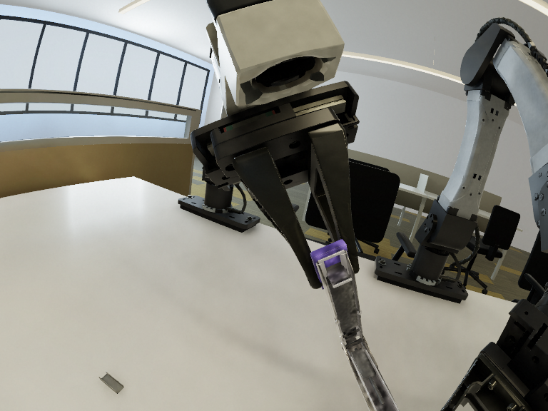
Work out which of the point at (375, 229) and the grey u-shaped channel at (113, 384) is closer to the camera. grey u-shaped channel at (113, 384)
How far away does the point at (387, 190) sit from the point where this was shot? Measure in centimeters. Number only. 111.9
What is the distance between the camera and the point at (19, 215)? Measure in centimeters. Number only. 29.7
How far away from the viewer does the point at (149, 258) sit? Measure in centimeters. Number only. 32.3
Estimate the distance between the camera and the point at (487, 151). Measure in centimeters. Number only. 24.7
Depth reading at the point at (245, 300)? Measure in centimeters. Number only. 28.7
Can you tell how far the point at (141, 292) is from the camera? Measure in centimeters. Number only. 25.1
